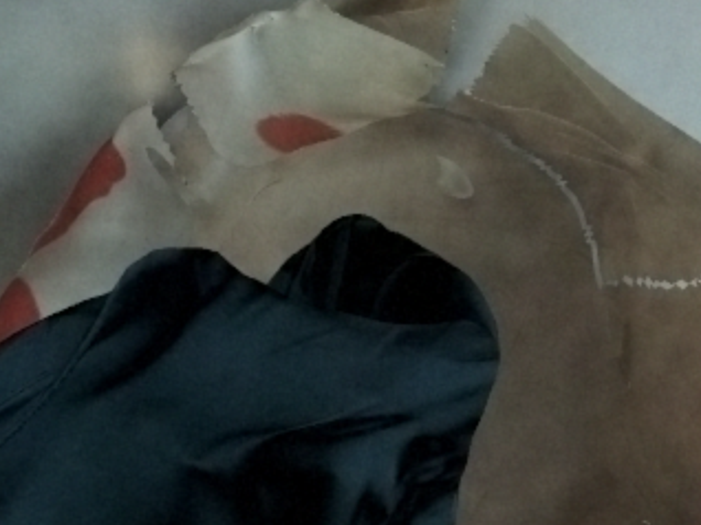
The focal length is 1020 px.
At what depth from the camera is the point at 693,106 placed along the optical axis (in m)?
0.532

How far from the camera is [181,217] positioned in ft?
1.529

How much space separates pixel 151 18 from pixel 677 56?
0.266 metres

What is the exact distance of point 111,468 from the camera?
166 millimetres

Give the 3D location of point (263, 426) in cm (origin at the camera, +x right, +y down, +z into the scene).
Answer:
(-1.4, 2.7, 16.6)

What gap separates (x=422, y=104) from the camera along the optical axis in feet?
1.438

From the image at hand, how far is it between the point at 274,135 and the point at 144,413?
31.0 centimetres

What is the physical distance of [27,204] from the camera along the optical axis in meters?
0.519

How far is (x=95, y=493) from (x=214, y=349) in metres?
0.032

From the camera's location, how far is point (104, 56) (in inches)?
20.27

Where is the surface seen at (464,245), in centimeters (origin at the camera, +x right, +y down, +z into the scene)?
(5.8, -0.8, 52.9)

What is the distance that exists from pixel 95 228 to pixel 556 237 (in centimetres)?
23.0

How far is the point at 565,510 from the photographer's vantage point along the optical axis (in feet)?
1.774

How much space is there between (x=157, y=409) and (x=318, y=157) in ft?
1.195

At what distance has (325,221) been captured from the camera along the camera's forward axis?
1.719 ft

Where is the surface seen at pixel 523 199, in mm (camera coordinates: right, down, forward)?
(88, -32, 525)

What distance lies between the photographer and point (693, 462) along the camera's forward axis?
47.1cm
